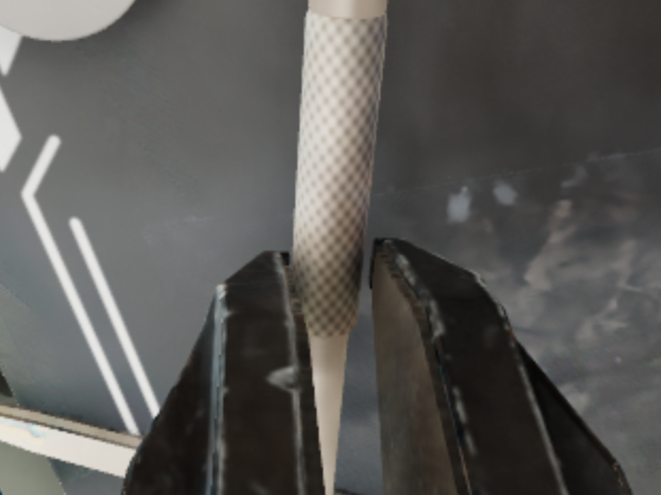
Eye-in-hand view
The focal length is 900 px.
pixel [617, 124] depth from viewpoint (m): 0.14
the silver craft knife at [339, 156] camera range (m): 0.10
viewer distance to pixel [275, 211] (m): 0.14
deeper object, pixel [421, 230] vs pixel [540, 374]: pixel [421, 230]
